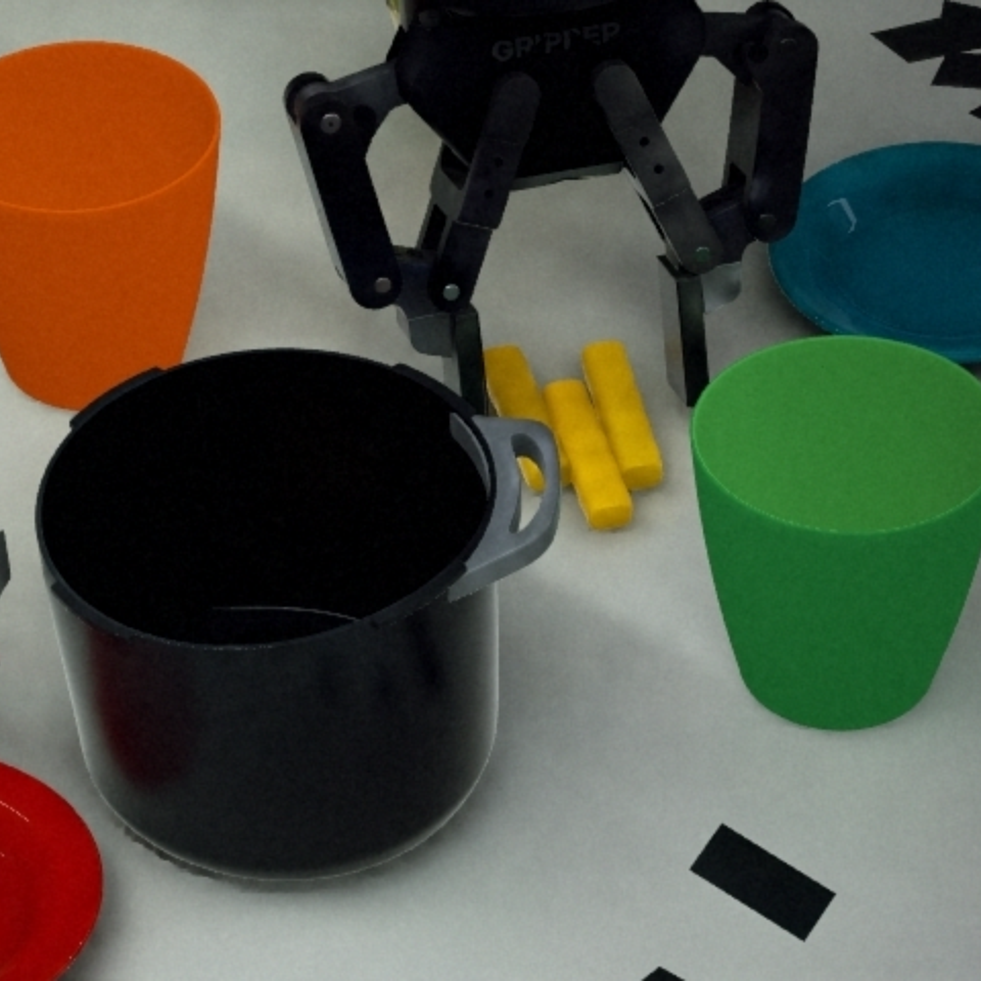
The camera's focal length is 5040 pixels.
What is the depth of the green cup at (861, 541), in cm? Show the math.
Physical span ≈ 9.9 cm
Edge pixels: (835, 335), (884, 723)
Span in pixels = √((884 − 835)² + (723 − 335)²) = 391 px
Distance = focal length × physical span / span in pixels = 5040 × 9.9 / 391 = 127.6 cm
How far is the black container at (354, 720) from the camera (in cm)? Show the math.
Physical span ≈ 13.5 cm
Edge pixels: (192, 864), (343, 353)
Span in pixels = √((343 − 192)² + (864 − 353)²) = 533 px
Distance = focal length × physical span / span in pixels = 5040 × 13.5 / 533 = 127.7 cm
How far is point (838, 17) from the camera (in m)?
1.515
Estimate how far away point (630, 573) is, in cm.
132.7
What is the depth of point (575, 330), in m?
1.406
